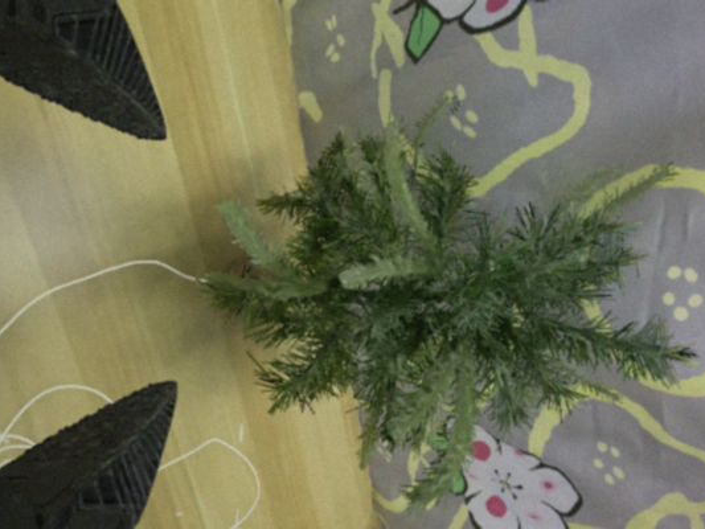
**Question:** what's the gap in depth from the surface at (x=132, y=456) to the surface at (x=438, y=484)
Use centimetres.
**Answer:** 10.5

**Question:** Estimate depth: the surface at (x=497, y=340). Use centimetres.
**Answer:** 29.1

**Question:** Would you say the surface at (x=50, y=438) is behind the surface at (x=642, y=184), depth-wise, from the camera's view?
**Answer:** no

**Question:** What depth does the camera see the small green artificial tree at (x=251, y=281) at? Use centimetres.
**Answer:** 27.6

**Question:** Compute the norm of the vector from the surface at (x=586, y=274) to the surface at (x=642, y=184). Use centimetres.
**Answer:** 6.9

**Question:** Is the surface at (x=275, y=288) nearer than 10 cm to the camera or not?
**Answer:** no

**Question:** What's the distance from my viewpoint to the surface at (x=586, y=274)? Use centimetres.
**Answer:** 29.6

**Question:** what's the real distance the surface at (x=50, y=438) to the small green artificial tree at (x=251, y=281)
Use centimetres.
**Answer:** 15.1

